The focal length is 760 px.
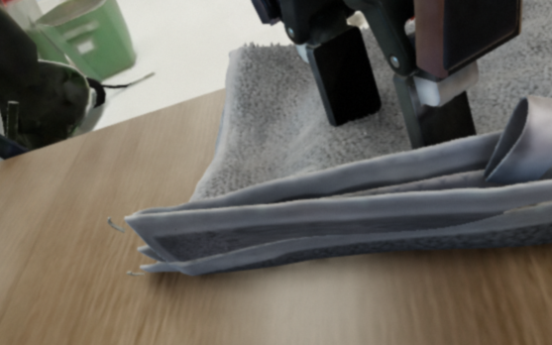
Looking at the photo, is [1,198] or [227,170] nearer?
[227,170]

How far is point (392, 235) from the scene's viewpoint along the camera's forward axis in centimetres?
24.2

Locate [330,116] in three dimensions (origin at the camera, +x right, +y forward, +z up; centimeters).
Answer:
(2.1, 30.0, 2.2)

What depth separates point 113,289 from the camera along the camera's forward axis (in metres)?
0.298

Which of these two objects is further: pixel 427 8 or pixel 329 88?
pixel 329 88

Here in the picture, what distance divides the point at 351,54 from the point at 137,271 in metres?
0.120

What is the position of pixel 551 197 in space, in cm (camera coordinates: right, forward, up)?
(7.6, 21.2, -0.7)

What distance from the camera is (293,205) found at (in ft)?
0.748

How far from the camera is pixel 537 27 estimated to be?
1.030 feet

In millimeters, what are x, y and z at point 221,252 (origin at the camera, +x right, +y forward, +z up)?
(-19, 264, -28)

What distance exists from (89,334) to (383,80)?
0.518ft

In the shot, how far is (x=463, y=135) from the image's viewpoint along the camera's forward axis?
0.836ft

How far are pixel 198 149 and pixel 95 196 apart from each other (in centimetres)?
5.6

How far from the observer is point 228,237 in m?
0.251

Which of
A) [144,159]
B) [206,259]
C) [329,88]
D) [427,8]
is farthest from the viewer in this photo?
[144,159]

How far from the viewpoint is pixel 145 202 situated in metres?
0.351

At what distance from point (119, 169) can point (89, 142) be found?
5.6 cm

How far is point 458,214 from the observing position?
0.731ft

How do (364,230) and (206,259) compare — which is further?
(206,259)

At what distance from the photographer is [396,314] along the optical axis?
0.757ft

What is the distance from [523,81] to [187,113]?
197mm

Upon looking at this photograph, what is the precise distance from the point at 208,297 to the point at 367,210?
2.99 inches

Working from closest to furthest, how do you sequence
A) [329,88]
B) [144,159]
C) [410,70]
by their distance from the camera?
[410,70], [329,88], [144,159]
